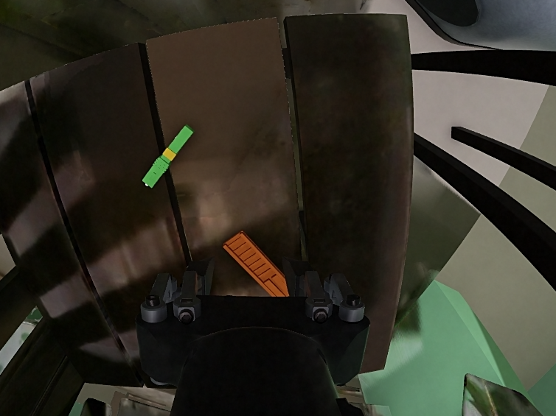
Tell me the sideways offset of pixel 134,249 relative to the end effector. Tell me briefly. Should be 9.1 cm to the left.
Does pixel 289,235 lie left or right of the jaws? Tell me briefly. I'd say right.
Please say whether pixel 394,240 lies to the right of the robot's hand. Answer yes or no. yes
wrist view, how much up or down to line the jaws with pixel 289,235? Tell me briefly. Move 1.7 cm up.
